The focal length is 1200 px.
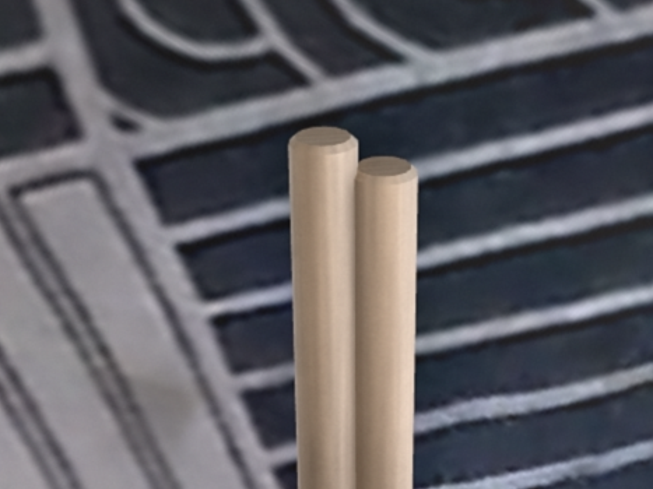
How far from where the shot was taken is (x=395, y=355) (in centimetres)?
9.5

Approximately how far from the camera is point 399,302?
0.093 metres

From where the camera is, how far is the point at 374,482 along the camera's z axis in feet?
0.327

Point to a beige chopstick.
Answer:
(390,396)

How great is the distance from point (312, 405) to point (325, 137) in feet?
0.073

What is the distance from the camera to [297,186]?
0.089 meters

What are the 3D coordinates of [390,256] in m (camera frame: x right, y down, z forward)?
(0.005, 0.001, 0.091)

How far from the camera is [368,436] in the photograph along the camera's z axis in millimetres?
98

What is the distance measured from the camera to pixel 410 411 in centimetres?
9.8

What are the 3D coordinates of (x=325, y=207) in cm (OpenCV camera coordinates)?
(0.0, -0.3, 8.9)

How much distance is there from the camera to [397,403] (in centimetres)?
9.7

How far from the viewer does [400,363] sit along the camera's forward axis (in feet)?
0.312

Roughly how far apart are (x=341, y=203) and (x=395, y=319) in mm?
11

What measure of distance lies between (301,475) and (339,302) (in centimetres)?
1.7
